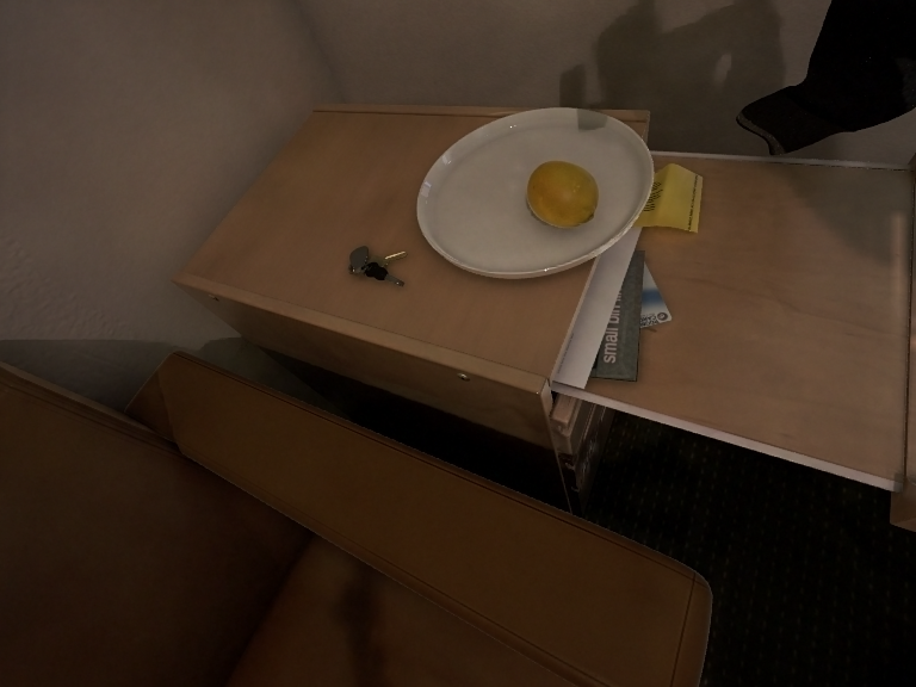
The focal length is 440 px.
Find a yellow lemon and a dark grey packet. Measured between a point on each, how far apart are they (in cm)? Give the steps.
Yellow lemon: pixel (564, 195), depth ≈ 41.5 cm
Dark grey packet: pixel (613, 364), depth ≈ 41.4 cm
Offset in the image plane ≈ 16.8 cm
Depth offset = 41.5 − 41.4 = 0.1 cm
Straight-line distance = √(offset in the image plane² + depth offset²) = √(16.8² + 0.1²) = 16.8 cm
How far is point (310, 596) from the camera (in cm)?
63.5
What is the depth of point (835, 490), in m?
0.887
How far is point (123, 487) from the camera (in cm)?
47.5
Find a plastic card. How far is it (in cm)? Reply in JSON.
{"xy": [651, 307], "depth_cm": 43.7}
